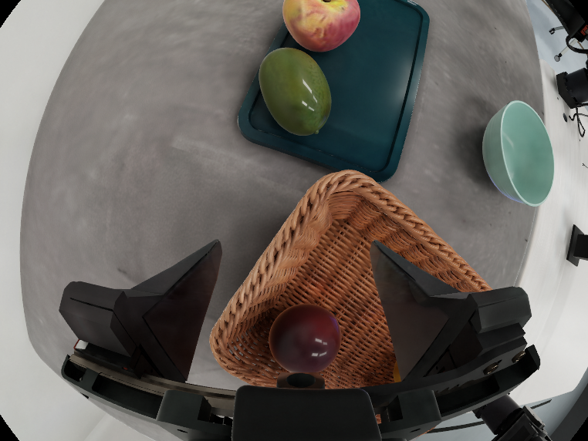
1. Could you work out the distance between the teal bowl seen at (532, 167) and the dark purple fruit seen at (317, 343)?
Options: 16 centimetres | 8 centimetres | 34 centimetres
34 centimetres
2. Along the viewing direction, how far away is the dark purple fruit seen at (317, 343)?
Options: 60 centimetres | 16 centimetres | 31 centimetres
16 centimetres
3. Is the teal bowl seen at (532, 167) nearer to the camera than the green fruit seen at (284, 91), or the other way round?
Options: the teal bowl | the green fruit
the green fruit
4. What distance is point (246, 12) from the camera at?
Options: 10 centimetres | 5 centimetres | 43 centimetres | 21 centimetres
21 centimetres
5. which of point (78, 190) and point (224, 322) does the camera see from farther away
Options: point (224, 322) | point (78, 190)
point (78, 190)
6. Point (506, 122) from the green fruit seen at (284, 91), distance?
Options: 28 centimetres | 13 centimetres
28 centimetres
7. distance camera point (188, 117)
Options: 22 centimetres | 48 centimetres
22 centimetres
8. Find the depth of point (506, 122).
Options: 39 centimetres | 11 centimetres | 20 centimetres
20 centimetres
